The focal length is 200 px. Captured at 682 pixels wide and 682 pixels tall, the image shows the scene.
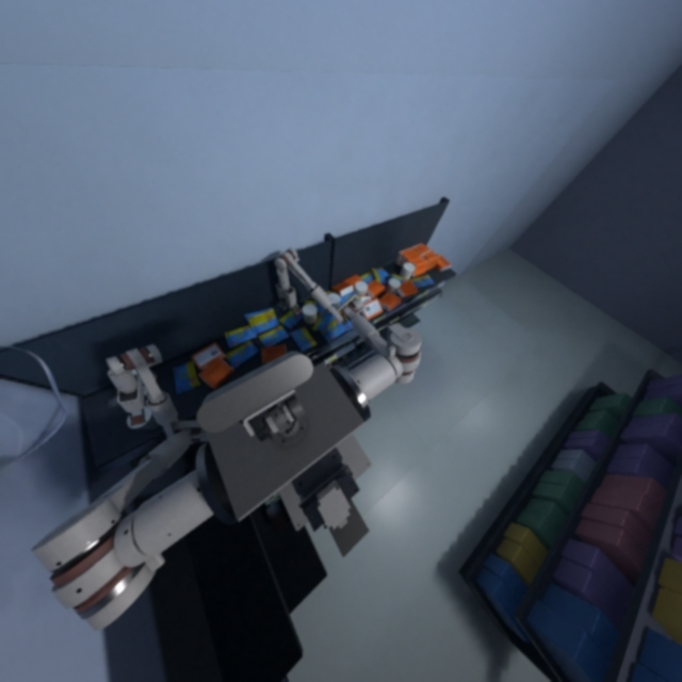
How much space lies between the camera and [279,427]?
0.283 metres

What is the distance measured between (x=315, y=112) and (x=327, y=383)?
2.619 ft

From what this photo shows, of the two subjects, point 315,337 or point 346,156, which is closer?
point 346,156

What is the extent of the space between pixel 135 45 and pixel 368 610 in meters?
2.496

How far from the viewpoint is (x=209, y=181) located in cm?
57.7

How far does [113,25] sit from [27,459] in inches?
42.21

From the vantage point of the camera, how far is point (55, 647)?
464mm

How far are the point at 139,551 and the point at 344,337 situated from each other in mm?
912

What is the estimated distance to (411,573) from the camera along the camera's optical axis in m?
1.356

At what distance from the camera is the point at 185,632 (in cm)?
74.0

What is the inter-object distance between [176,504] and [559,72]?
7.675 ft

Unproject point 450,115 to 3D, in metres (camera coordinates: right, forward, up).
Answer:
(0.474, 0.860, 0.979)

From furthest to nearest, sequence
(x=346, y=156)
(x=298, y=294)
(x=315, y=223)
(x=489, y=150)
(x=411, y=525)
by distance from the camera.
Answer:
(x=411, y=525), (x=489, y=150), (x=298, y=294), (x=315, y=223), (x=346, y=156)

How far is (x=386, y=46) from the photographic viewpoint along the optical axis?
1.889 feet

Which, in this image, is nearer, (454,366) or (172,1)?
(172,1)

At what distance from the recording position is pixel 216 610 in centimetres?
85.5

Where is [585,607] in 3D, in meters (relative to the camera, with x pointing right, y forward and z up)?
(1.087, 0.880, -1.186)

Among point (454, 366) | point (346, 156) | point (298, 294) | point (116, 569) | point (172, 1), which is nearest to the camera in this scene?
point (116, 569)

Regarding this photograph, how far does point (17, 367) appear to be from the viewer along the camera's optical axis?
0.604 m

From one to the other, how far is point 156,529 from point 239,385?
34.1 centimetres

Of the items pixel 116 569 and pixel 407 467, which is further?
pixel 407 467

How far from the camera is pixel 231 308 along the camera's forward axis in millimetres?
899

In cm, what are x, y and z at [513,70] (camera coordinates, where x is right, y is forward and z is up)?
(75.9, 87.3, 119.1)
